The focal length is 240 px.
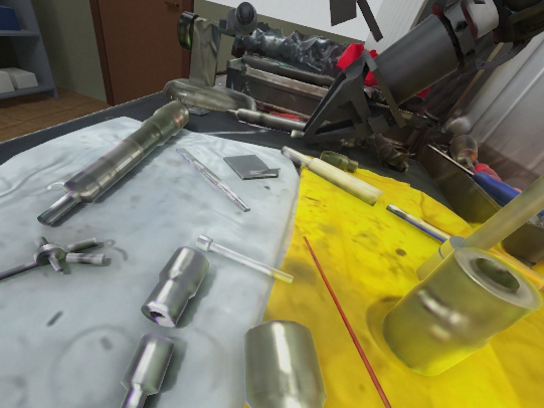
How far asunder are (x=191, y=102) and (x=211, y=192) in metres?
0.24

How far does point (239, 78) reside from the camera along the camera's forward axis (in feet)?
1.47

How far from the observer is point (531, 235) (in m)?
0.23

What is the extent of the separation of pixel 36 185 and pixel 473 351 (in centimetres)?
25.7

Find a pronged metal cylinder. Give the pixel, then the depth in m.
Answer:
(284, 404), 0.069 m

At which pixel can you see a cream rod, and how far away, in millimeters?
(352, 188), 247 millimeters

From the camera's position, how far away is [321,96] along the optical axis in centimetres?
44.3

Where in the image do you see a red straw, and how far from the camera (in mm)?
(374, 377), 106 mm

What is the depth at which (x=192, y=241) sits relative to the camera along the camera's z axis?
0.468ft

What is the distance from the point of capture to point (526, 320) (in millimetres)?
172

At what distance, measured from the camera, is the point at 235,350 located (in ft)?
0.33

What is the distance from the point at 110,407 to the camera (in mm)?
71

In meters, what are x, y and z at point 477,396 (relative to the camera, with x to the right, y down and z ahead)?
(0.094, 0.092, 0.116)

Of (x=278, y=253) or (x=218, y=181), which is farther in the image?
(x=218, y=181)

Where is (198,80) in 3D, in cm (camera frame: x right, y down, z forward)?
(-12.2, -19.1, 37.8)

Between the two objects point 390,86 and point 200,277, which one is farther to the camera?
point 390,86

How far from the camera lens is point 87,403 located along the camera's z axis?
0.07m

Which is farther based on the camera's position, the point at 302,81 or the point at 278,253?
the point at 302,81

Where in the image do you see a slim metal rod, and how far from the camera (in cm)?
(203, 240), 13.6 cm

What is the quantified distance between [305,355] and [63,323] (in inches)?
3.95

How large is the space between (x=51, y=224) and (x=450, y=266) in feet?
0.66
